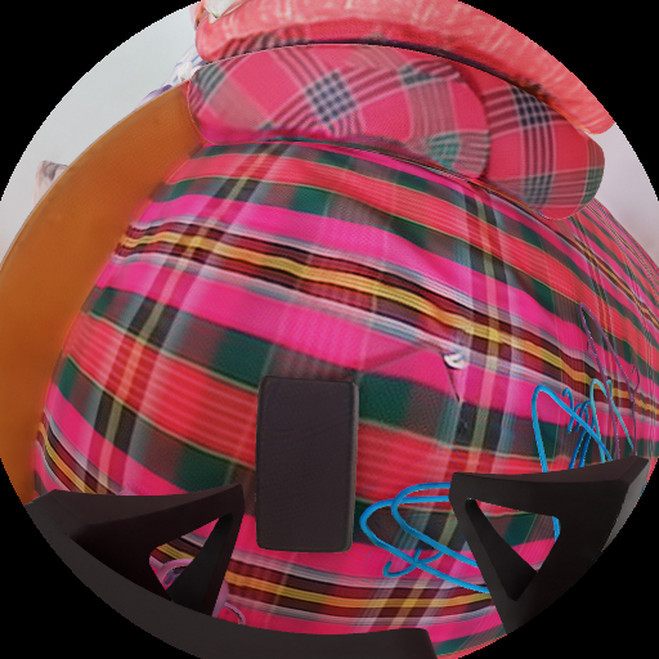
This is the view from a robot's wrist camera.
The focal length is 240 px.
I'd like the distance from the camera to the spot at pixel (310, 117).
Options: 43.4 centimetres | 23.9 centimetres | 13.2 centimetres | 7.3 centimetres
23.9 centimetres
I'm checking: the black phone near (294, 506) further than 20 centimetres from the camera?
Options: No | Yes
No
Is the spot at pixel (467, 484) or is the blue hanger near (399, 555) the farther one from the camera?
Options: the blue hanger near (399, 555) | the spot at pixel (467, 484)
the blue hanger near (399, 555)
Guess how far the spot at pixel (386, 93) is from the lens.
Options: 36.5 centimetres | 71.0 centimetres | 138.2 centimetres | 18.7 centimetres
18.7 centimetres
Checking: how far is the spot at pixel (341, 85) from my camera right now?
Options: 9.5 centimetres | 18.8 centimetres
18.8 centimetres
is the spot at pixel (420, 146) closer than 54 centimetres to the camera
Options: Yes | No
Yes
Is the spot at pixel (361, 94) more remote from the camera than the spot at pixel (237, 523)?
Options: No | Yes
Yes
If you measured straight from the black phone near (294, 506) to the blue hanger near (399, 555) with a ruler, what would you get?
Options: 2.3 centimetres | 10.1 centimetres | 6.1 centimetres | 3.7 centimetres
10.1 centimetres
